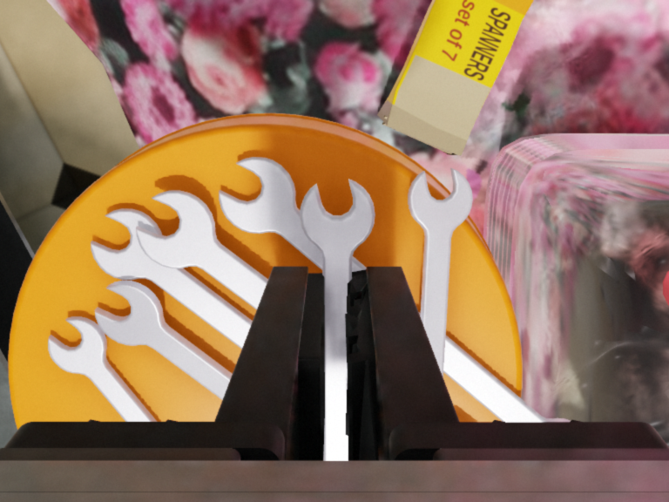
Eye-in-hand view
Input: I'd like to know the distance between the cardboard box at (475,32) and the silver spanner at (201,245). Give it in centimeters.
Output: roughly 22.6 cm
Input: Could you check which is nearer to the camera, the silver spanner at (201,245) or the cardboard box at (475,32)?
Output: the silver spanner
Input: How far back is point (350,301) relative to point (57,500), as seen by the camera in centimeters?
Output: roughly 8.3 cm
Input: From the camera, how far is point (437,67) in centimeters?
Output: roughly 38.6 cm
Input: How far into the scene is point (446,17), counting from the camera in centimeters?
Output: roughly 38.0 cm
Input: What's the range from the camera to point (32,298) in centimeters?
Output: roughly 20.0 cm
